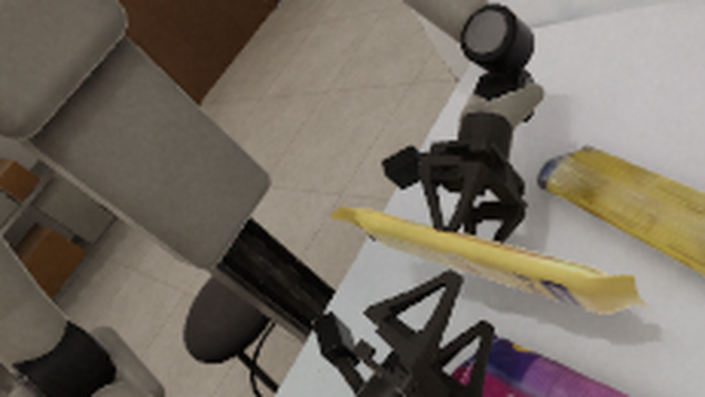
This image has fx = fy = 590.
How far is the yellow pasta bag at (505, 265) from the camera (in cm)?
55.1
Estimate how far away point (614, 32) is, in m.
0.81
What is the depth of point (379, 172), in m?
2.27
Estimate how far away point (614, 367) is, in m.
0.54
